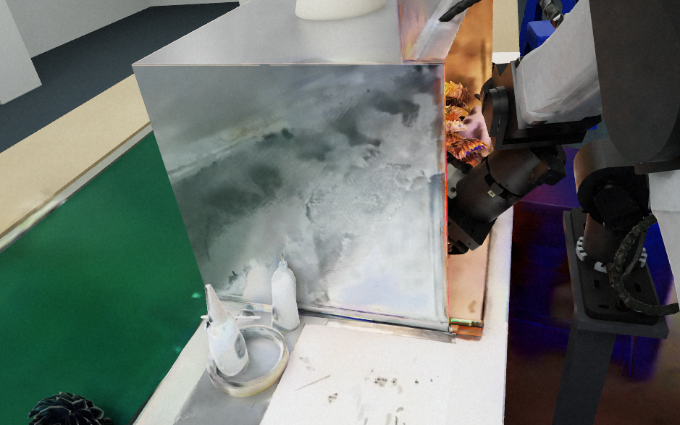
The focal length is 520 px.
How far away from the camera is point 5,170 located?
40.95 inches

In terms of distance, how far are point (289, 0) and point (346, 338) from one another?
0.43 metres

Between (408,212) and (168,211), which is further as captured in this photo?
(168,211)

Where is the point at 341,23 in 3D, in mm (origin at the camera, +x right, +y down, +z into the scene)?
(2, -195, 533)

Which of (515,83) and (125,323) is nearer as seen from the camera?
(515,83)

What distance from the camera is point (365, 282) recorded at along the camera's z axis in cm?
55.5

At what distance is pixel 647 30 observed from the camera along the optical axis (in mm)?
192

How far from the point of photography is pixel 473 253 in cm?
64.9

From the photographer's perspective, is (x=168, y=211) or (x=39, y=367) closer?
(x=39, y=367)

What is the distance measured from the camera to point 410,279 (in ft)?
1.75

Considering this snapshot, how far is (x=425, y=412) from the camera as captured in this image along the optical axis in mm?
487

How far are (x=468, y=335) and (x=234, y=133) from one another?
32.3 cm

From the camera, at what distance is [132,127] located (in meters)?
1.16

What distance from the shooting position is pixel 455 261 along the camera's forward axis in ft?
2.10

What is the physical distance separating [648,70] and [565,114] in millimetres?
203

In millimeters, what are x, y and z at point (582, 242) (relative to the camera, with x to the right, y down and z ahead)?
(287, 36, 608)

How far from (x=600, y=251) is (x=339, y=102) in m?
0.35
